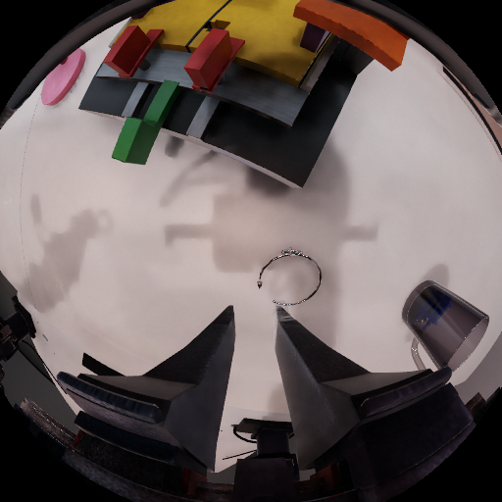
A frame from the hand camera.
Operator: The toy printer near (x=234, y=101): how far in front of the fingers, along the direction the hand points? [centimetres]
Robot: 2.1 cm
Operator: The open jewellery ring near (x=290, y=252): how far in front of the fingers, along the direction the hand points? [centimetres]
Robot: 5.9 cm
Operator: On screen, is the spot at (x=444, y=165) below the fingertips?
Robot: no
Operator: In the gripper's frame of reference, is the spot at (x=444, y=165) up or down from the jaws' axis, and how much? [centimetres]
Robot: up: 11.2 cm
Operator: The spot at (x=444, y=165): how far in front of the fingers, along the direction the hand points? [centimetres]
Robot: 6.6 cm
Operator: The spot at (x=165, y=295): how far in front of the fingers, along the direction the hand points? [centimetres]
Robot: 7.0 cm
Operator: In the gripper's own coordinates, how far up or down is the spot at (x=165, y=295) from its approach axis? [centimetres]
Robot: down: 3.4 cm
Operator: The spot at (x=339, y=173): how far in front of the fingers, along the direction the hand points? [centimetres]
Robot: 6.8 cm
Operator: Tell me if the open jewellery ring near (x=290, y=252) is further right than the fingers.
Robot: yes
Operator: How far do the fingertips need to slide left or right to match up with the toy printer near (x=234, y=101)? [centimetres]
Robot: left: 1.0 cm
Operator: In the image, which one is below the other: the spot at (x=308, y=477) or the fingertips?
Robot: the spot at (x=308, y=477)
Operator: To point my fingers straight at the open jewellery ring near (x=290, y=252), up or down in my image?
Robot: up
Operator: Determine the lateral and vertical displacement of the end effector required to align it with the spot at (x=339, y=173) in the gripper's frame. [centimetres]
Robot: right: 6.9 cm and up: 7.8 cm
